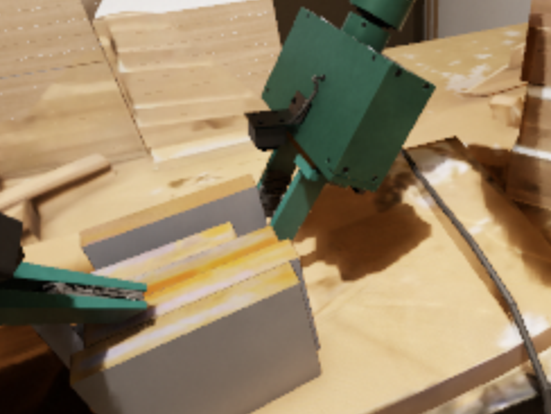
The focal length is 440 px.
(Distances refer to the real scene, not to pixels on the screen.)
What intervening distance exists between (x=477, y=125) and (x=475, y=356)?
0.401 m

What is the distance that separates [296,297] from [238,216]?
0.355ft

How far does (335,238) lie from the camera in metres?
0.439

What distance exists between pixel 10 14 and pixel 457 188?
21.48 inches

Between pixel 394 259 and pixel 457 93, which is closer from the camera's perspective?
pixel 394 259

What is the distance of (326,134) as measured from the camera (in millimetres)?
302

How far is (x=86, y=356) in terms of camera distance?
26.9cm

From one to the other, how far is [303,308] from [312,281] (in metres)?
0.120

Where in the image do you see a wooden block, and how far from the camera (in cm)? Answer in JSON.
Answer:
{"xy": [89, 39], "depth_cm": 60.3}

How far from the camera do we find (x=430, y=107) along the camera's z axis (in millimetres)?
665

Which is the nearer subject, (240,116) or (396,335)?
(396,335)

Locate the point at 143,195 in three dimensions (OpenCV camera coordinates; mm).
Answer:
(-157, -18, 624)

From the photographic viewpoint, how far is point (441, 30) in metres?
1.910

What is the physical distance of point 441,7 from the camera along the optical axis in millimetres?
1850

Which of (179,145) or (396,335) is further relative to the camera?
(179,145)

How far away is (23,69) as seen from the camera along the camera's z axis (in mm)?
617

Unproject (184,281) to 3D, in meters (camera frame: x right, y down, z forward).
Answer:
(-0.050, 0.043, 0.293)

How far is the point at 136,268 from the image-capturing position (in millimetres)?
312

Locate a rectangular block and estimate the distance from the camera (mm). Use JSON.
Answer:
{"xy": [231, 340], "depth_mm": 280}
